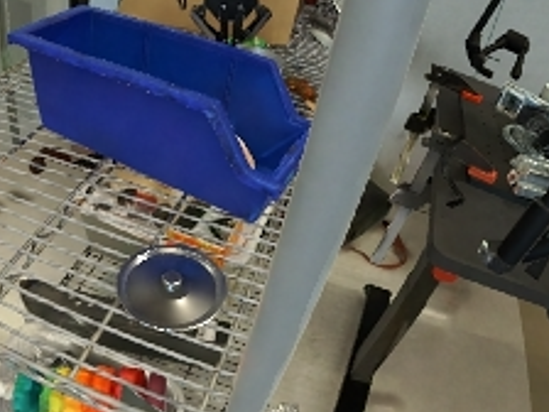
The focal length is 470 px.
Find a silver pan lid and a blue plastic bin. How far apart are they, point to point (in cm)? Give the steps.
Silver pan lid: at (143, 285), depth: about 40.5 cm
Blue plastic bin: at (172, 136), depth: about 46.5 cm
Offset in the image plane: about 14.1 cm
Depth offset = 46.5 - 40.5 = 6.0 cm
Straight-line distance = sqrt(offset in the image plane^2 + depth offset^2) = sqrt(14.1^2 + 6.0^2) = 15.3 cm
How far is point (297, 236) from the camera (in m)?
0.171
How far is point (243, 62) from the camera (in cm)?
51.6
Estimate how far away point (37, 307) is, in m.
0.911
